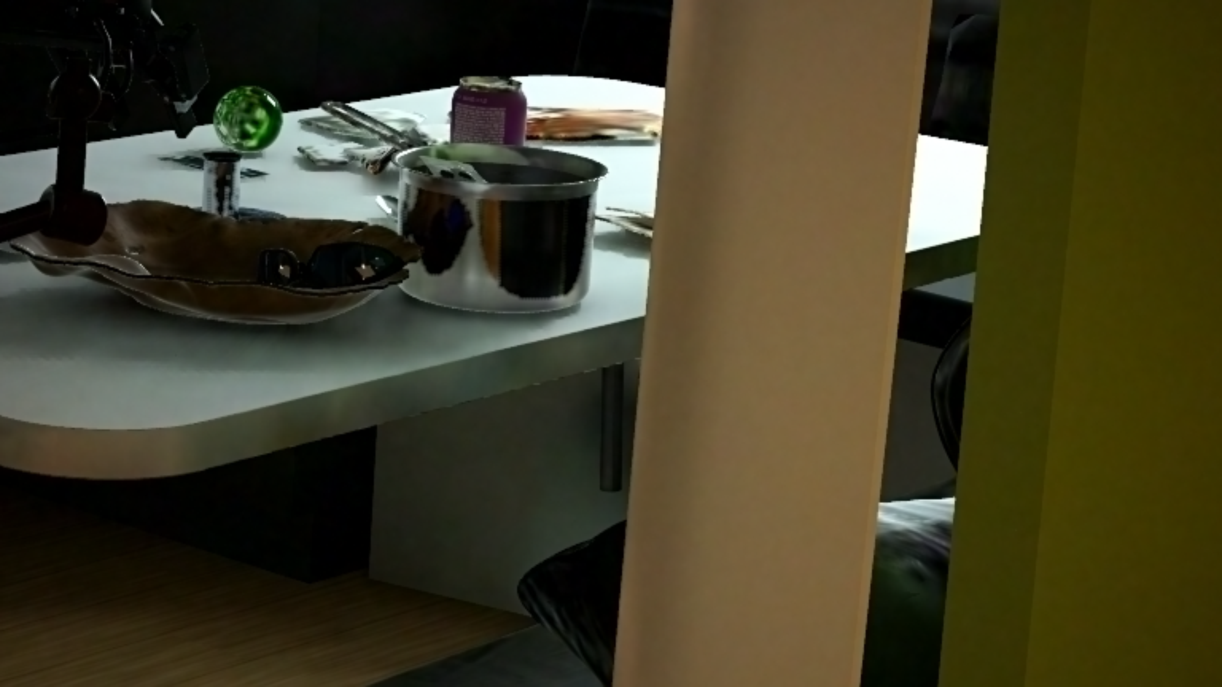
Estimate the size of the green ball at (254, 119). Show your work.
True size ≈ 6.5 cm
Endpoints: (213, 119), (282, 119)
Size in the image = 282 - 213 = 69 px
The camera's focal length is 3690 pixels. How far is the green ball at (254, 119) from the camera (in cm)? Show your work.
Depth = focal length * true size / size in the image = 3690 * 6.5 / 69 = 347.6 cm
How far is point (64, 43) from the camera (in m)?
2.799
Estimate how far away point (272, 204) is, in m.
3.244
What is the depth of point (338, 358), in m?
2.702
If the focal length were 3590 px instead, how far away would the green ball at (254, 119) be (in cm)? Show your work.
Depth = focal length * true size / size in the image = 3590 * 6.5 / 69 = 338.2 cm
